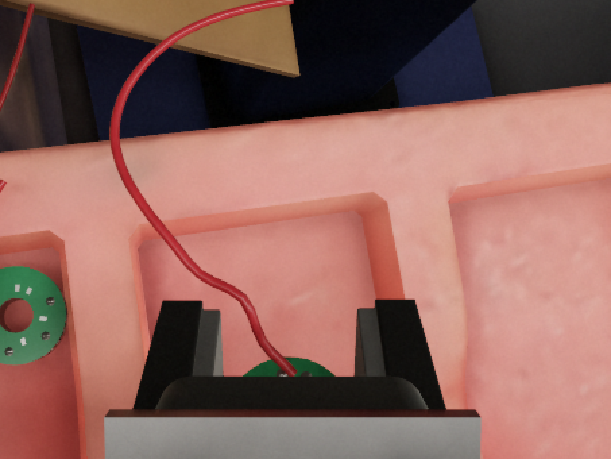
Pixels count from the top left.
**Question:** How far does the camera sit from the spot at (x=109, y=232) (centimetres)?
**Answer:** Roughly 21.6 centimetres

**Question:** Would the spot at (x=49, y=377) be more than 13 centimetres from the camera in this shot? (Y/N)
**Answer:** Y

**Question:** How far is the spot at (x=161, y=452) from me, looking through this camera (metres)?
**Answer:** Roughly 0.066 metres

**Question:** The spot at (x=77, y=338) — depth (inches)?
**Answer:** Roughly 8.3 inches

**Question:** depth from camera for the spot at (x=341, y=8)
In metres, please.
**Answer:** Roughly 0.616 metres

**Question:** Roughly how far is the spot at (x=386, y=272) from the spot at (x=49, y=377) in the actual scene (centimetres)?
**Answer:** Roughly 8.8 centimetres

